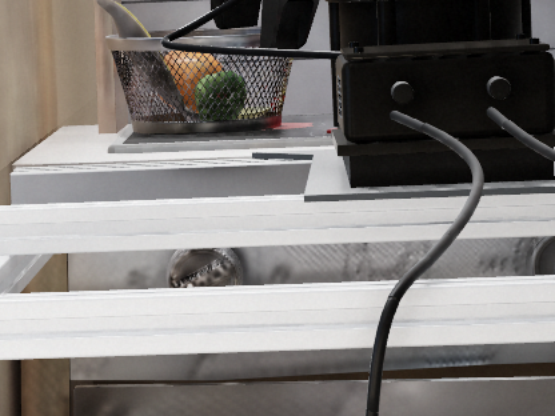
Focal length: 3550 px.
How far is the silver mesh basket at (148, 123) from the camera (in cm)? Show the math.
Real size ~ 9.6 cm
Edge pixels: (121, 82), (287, 82)
Apparent size = 287 - 121 = 166 px
Depth = focal length * real size / apparent size = 3550 * 9.6 / 166 = 205.3 cm
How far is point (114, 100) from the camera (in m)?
2.017
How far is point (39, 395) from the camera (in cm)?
184.5
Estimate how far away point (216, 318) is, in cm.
117.7
